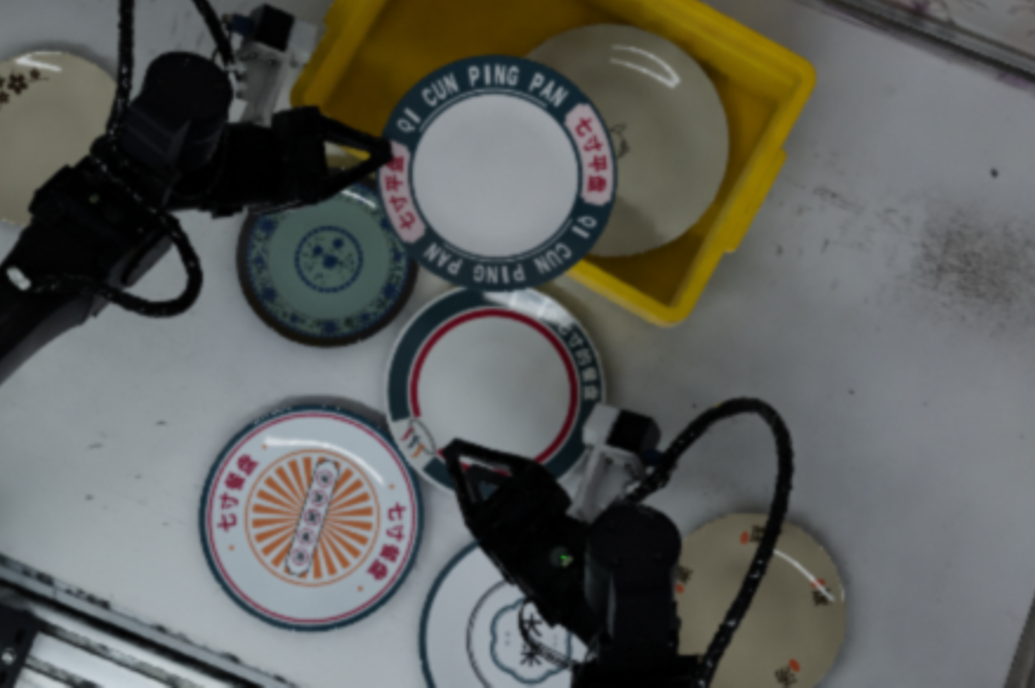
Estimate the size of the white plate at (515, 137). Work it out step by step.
Actual size ≈ 18.3 cm
Edge pixels: (375, 173), (617, 173)
Apparent size = 617 - 375 = 242 px
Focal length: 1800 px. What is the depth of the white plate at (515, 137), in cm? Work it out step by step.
Depth = focal length · actual size / apparent size = 1800 · 18.3 / 242 = 136.1 cm
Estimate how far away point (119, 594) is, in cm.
146.3
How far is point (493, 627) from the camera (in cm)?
145.5
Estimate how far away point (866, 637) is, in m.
1.460
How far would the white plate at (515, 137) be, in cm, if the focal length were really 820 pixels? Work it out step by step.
Depth = focal length · actual size / apparent size = 820 · 18.3 / 242 = 62.0 cm
